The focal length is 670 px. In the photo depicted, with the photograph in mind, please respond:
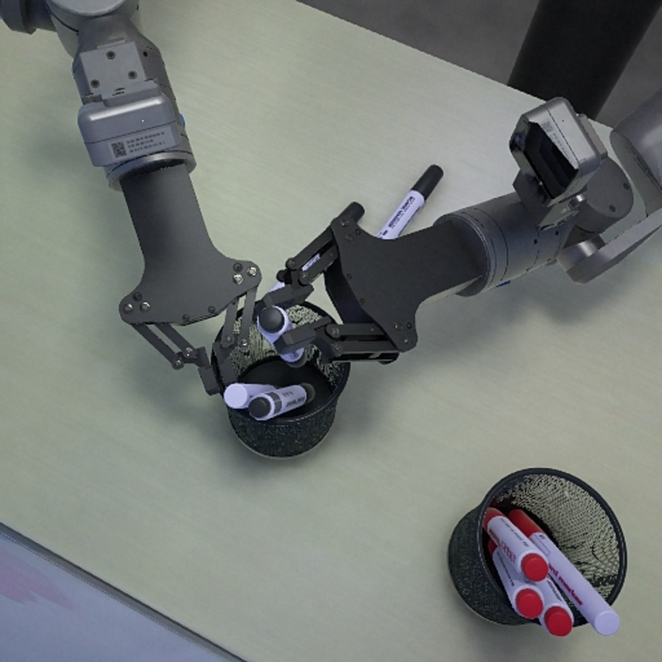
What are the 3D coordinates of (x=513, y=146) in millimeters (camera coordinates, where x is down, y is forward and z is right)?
(-98, 354, 97)

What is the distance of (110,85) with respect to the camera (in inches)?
14.53

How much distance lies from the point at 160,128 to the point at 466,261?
0.211 m

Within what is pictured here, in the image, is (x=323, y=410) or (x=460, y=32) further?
(x=460, y=32)

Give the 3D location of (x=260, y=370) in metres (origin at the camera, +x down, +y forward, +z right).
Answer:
(0.032, 0.540, -0.057)

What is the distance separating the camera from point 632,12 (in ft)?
2.338

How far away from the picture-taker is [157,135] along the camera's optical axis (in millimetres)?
299

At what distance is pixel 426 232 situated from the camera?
16.52 inches

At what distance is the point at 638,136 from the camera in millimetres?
465

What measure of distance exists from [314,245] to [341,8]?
1631 mm

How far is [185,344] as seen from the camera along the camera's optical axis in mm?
414

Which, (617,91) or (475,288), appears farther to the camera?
(617,91)

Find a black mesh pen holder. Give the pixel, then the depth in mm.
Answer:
(475, 546), 394 mm

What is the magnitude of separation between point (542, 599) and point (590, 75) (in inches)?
25.87

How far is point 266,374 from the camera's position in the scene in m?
0.539

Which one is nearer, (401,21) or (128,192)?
(128,192)

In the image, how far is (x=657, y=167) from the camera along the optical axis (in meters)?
0.461

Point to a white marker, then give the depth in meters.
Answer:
(573, 587), 0.384 meters

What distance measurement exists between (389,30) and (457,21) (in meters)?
0.190
